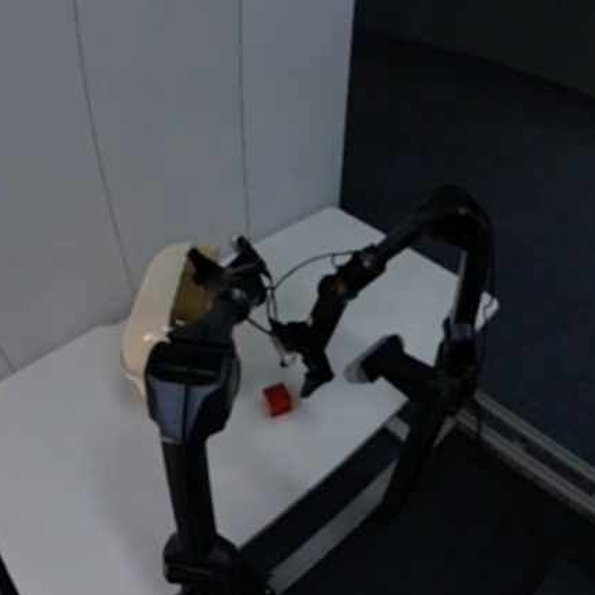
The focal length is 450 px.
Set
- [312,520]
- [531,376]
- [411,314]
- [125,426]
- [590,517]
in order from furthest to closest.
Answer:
[531,376], [312,520], [411,314], [125,426], [590,517]

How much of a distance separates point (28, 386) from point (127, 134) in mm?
664

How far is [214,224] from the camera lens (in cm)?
126.5

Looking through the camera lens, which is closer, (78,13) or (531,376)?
(78,13)

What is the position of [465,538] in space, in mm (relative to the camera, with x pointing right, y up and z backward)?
(297, -450, -705)

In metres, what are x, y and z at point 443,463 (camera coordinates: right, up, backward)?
(0.285, -0.337, -0.827)

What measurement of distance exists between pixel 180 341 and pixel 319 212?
44.18 inches

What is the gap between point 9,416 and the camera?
3.015 feet

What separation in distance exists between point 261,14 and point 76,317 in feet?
2.986

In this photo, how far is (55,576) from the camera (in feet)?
2.179

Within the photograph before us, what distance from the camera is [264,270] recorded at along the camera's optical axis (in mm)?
850

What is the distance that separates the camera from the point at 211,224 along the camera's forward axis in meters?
1.258

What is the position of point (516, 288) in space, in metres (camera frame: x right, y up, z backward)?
(1.263, 0.041, -2.385)

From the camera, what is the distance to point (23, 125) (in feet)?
2.455

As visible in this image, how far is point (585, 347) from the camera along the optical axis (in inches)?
79.97

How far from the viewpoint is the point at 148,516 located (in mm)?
780

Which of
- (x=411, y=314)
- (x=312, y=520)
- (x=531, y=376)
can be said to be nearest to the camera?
(x=411, y=314)

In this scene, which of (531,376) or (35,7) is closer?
(35,7)

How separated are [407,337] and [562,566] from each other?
26.77 inches

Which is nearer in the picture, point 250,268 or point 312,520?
point 250,268

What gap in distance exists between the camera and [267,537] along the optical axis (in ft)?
4.700

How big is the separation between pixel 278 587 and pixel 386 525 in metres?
0.226

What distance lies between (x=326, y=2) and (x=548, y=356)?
1895mm
